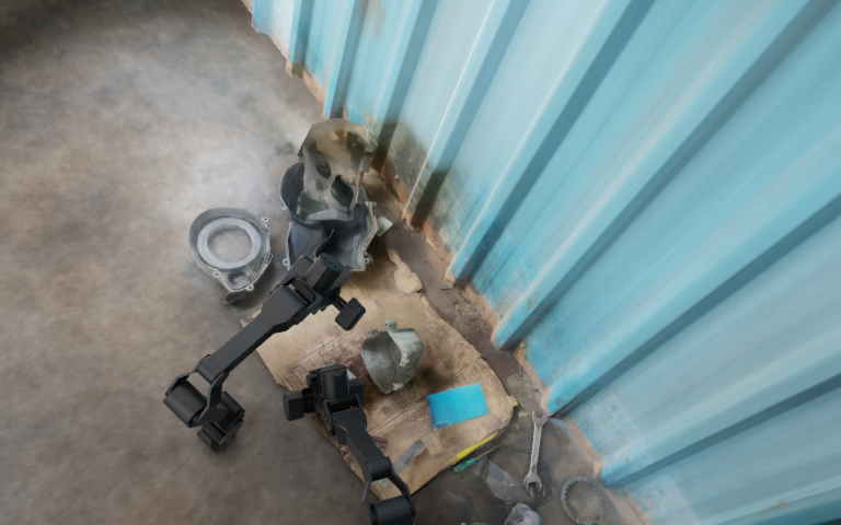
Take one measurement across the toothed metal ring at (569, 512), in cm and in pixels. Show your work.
True size ≈ 11.7 cm
Opposite edges: (565, 483), (600, 518)
Apparent size = √((600 - 565)² + (518 - 483)²) = 49 px
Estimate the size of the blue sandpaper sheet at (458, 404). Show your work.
True size ≈ 15.2 cm
Opposite edges: (428, 412), (484, 399)
Apparent size = √((484 - 428)² + (412 - 399)²) = 57 px
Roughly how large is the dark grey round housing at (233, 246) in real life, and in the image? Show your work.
True size ≈ 21.8 cm
Opposite edges: (202, 268), (270, 223)
Apparent size = √((270 - 202)² + (268 - 223)²) = 82 px
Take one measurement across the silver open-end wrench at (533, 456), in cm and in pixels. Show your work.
True size ≈ 17.0 cm
Opposite edges: (532, 482), (537, 416)
Apparent size = √((537 - 532)² + (482 - 416)²) = 66 px
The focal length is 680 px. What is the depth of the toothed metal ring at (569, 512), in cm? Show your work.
Depth = focal length × true size / apparent size = 680 × 11.7 / 49 = 162.4 cm
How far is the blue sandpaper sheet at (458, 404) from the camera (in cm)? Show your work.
Depth = focal length × true size / apparent size = 680 × 15.2 / 57 = 181.3 cm
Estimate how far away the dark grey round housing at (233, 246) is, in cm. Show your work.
Depth = focal length × true size / apparent size = 680 × 21.8 / 82 = 180.8 cm
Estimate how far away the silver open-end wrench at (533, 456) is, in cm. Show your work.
Depth = focal length × true size / apparent size = 680 × 17.0 / 66 = 175.2 cm
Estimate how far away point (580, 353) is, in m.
1.636
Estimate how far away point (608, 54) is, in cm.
120.6
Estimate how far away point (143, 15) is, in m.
2.169
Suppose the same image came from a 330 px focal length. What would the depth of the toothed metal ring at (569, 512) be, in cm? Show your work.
Depth = focal length × true size / apparent size = 330 × 11.7 / 49 = 78.8 cm
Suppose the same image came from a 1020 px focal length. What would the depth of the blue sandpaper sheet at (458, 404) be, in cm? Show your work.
Depth = focal length × true size / apparent size = 1020 × 15.2 / 57 = 272.0 cm
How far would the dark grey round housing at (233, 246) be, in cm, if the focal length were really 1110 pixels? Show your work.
Depth = focal length × true size / apparent size = 1110 × 21.8 / 82 = 295.1 cm
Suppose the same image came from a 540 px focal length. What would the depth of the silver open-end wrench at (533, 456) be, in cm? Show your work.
Depth = focal length × true size / apparent size = 540 × 17.0 / 66 = 139.1 cm
